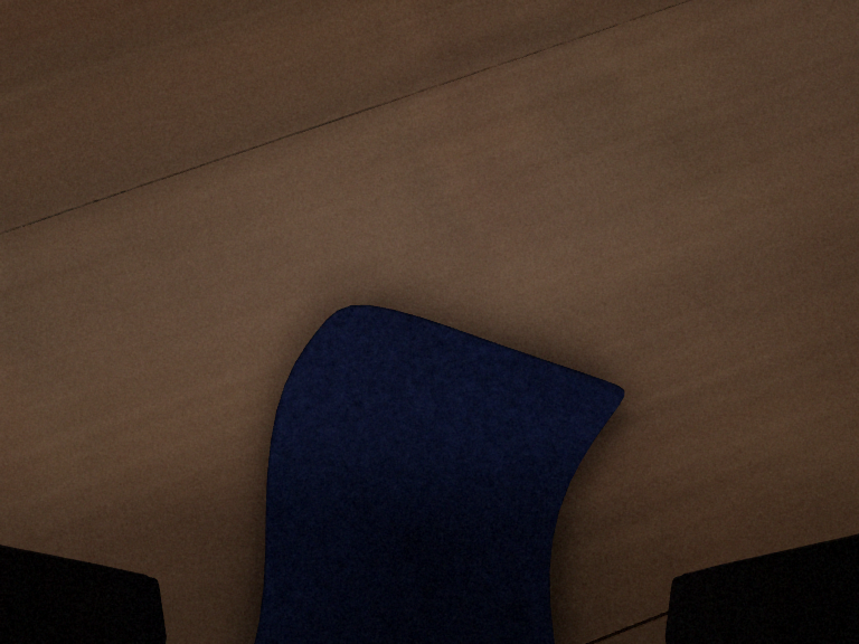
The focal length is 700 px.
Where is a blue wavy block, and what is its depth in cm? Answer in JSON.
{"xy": [360, 474], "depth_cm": 15.7}
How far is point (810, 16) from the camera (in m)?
0.197
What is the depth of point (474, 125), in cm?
19.2
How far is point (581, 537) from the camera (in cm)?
17.1
